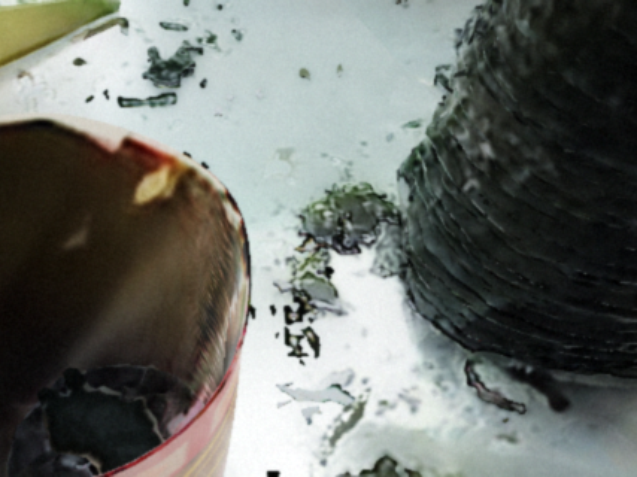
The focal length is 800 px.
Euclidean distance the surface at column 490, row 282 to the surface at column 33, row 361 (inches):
10.4
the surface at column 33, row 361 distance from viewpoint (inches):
17.2
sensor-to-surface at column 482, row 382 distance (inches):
19.5
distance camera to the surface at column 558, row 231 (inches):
16.8
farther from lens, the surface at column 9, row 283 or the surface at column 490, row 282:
surface at column 490, row 282
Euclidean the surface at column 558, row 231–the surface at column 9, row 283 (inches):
11.2
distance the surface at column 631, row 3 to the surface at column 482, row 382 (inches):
9.6
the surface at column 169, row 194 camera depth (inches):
14.1
